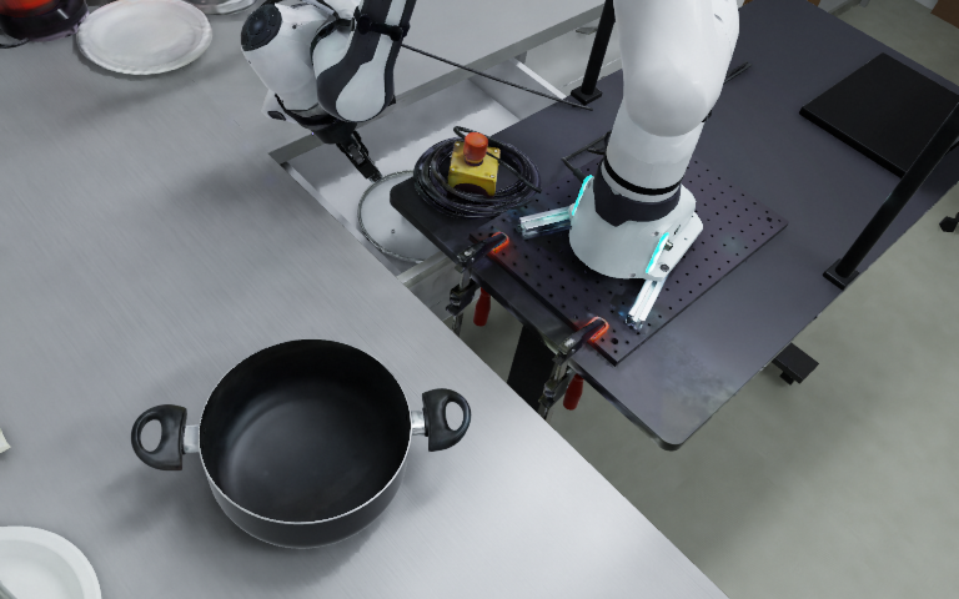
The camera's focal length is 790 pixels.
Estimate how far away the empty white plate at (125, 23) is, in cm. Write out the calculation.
True span ≈ 23.6 cm
Edges: (76, 37), (211, 37)
Span in pixels = 211 − 76 = 135 px
Distance from the camera = focal length × true span ÷ span in pixels = 790 × 23.6 ÷ 135 = 138.1 cm
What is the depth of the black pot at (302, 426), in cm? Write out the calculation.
True span ≈ 25.4 cm
Edges: (234, 523), (355, 347)
Span in pixels = √((355 − 234)² + (523 − 347)²) = 214 px
Distance from the camera = focal length × true span ÷ span in pixels = 790 × 25.4 ÷ 214 = 93.8 cm
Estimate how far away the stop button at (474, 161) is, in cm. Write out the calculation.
True span ≈ 9.2 cm
Edges: (470, 193), (478, 133)
Span in pixels = √((478 − 470)² + (193 − 133)²) = 61 px
Distance from the camera = focal length × true span ÷ span in pixels = 790 × 9.2 ÷ 61 = 119.1 cm
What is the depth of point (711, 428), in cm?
219.5
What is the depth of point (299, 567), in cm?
91.7
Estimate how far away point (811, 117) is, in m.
1.525
